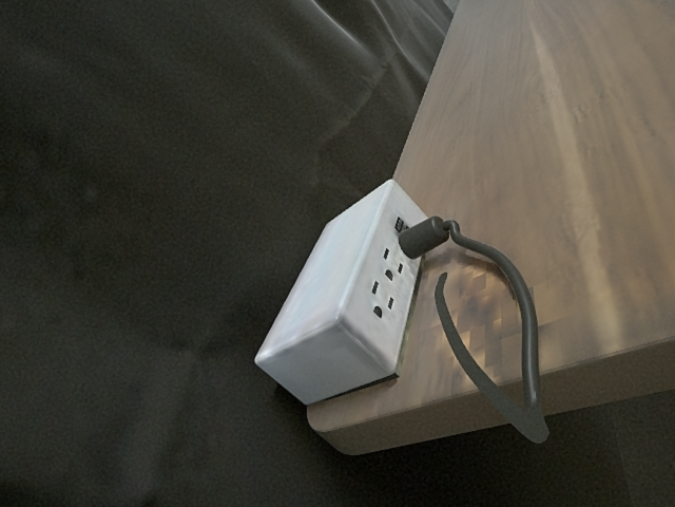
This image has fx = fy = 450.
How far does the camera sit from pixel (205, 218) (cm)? 26.9
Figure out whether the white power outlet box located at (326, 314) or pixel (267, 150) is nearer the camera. white power outlet box located at (326, 314)
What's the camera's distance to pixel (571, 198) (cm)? 23.2
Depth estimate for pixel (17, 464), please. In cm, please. 14.7
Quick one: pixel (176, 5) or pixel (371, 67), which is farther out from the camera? pixel (371, 67)
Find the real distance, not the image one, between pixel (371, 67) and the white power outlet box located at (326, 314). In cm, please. 44.0
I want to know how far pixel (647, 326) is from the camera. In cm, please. 15.0
